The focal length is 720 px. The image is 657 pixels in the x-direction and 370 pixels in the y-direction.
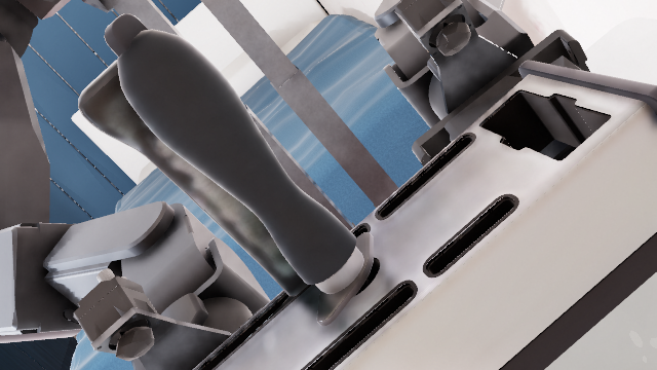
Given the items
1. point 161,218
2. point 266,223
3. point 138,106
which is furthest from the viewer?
point 161,218

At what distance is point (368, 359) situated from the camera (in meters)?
0.202

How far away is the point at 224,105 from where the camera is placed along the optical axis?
206 mm

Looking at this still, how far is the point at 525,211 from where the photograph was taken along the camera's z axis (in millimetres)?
202

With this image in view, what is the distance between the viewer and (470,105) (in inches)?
14.96

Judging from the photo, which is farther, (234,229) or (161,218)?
(161,218)

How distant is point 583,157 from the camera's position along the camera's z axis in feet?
0.662

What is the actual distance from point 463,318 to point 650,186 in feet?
0.218

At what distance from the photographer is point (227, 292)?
413 mm

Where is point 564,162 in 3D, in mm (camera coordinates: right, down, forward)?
(68, -6, 205)

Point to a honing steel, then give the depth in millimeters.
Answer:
[202,99], 202 millimeters

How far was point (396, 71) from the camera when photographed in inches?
17.99

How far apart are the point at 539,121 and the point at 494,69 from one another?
11.8cm

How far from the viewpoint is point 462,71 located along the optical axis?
0.373 m

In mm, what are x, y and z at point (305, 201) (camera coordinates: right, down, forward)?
(-7, 5, 225)

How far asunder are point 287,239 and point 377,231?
0.041 m

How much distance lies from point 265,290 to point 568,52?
136.4 cm

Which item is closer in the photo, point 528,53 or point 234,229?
point 234,229
